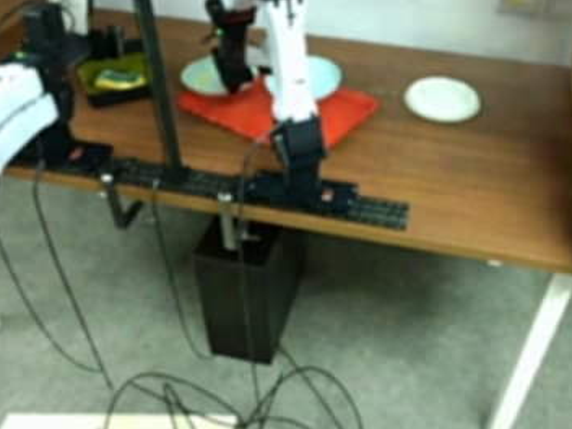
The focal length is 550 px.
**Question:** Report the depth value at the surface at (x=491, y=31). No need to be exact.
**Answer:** 1.5 metres or so.

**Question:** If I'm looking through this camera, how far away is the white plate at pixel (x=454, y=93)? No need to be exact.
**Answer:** Close to 1.3 metres.

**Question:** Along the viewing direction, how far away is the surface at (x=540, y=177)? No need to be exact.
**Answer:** 1.1 metres, roughly.

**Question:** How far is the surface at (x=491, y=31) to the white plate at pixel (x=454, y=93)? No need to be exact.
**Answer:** Roughly 0.3 metres.

